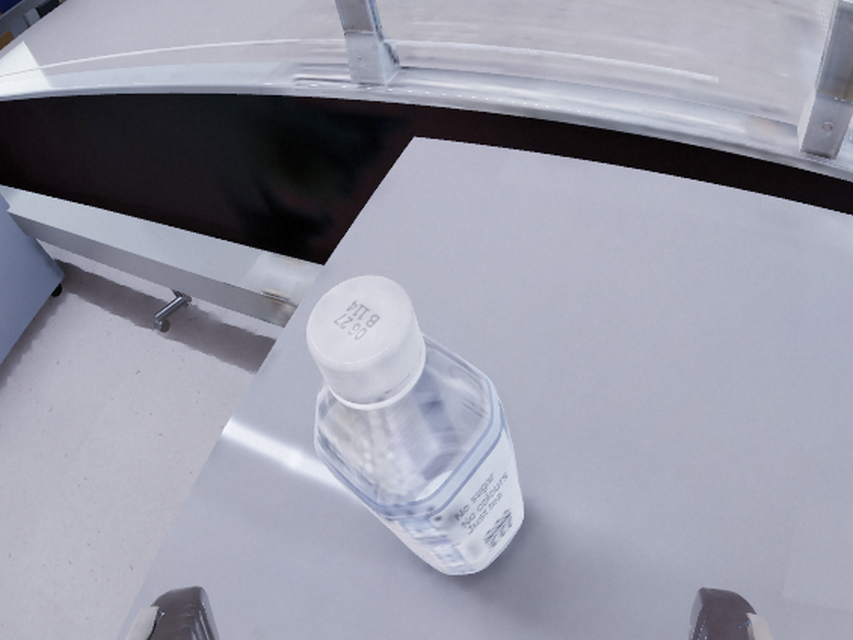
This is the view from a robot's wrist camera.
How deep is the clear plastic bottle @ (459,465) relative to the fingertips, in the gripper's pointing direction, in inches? 1.7 inches
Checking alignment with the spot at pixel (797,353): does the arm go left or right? right
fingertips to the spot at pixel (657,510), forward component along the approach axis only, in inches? 6.1 inches
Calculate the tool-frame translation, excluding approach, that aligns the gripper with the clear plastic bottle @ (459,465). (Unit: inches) right: 0.1 inches and up: 1.1 inches
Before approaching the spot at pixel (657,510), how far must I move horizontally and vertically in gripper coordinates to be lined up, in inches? right: 4.1 inches and down: 1.8 inches
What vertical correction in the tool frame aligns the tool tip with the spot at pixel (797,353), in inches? up: 1.2 inches
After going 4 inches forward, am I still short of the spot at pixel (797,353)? yes
